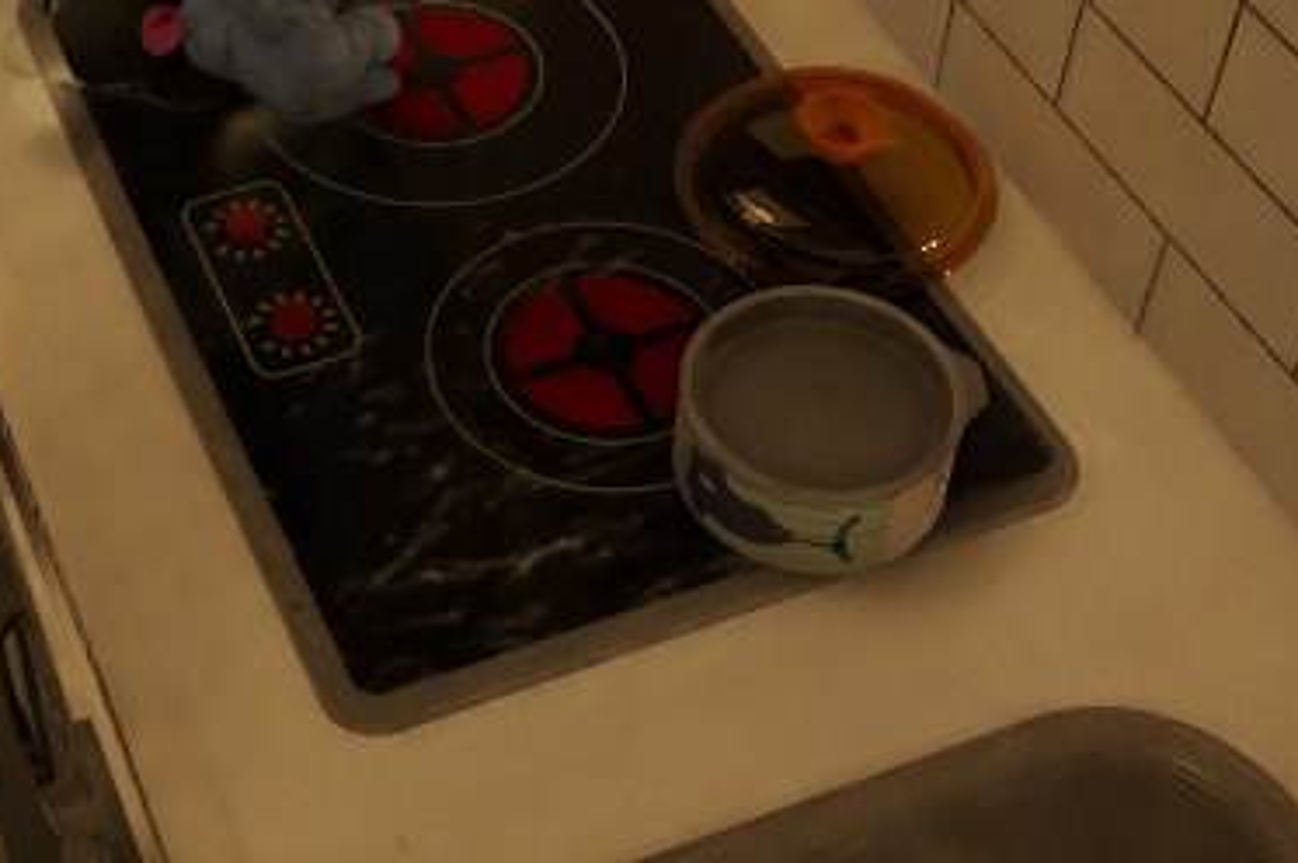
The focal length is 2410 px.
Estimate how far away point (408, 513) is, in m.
0.573
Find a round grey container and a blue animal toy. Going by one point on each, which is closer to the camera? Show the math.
Round grey container: at (843, 457), depth ≈ 55.5 cm
Blue animal toy: at (290, 29), depth ≈ 65.2 cm
Compare the depths: 55.5 < 65.2
Closer to the camera: round grey container
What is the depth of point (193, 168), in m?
0.658
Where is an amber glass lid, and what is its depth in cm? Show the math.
Position in the image: (795, 168)
Edge pixels: (672, 159), (998, 197)
Span in pixels = √((998 - 672)² + (197 - 159)²) = 328 px
True span ≈ 8.6 cm
Distance from the camera = focal length · true span / span in pixels = 2410 · 8.6 / 328 = 63.2 cm
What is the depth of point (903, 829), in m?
0.515
